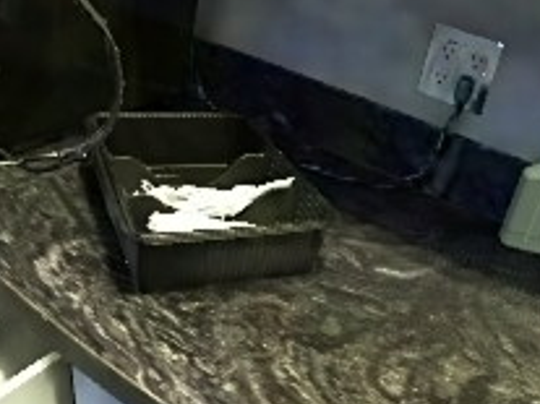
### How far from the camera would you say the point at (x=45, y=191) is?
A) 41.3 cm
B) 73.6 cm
B)

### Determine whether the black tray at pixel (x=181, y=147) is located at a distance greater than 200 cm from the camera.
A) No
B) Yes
A)

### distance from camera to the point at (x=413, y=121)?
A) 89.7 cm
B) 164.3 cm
A)

